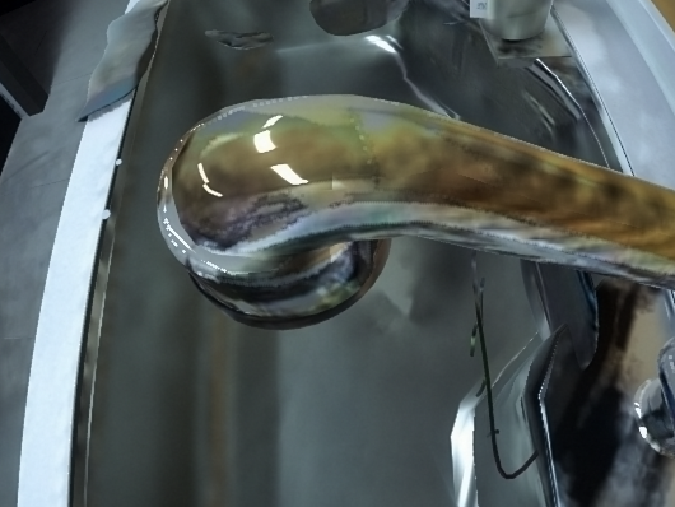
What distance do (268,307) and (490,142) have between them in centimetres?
7.1

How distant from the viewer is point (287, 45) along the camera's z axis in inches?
30.64

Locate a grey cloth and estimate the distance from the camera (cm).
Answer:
(129, 47), 53.2 cm

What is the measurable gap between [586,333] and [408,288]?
0.286 meters

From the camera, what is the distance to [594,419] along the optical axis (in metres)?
0.308

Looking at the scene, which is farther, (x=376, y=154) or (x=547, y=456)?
(x=547, y=456)

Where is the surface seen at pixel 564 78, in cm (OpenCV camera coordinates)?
(22.7, -17.5, 45.1)

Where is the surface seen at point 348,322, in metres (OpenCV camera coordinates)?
(0.013, 0.079, 0.576)

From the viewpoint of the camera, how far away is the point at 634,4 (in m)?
0.424

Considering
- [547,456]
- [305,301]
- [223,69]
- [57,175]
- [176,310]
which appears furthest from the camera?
[57,175]

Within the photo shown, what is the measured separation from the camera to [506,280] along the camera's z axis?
567 mm

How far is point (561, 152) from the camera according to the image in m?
0.494

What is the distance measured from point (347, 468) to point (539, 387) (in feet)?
0.824

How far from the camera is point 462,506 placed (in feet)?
1.505

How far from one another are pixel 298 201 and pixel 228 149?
2.1 cm

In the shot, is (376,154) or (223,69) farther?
(223,69)

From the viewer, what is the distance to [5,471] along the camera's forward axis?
1162mm

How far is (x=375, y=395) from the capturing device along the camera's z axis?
1.744 feet

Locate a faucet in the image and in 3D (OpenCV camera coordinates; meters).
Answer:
[275, 192], at (-0.013, -0.013, 0.108)
